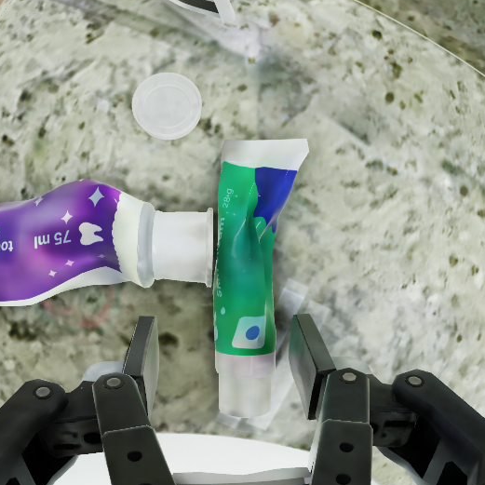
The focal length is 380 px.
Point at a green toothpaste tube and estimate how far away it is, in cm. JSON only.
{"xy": [245, 346], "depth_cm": 13.8}
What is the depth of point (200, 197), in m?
0.170
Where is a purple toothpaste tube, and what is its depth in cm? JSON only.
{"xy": [14, 274], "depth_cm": 14.4}
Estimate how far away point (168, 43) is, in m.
0.180
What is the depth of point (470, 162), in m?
0.169
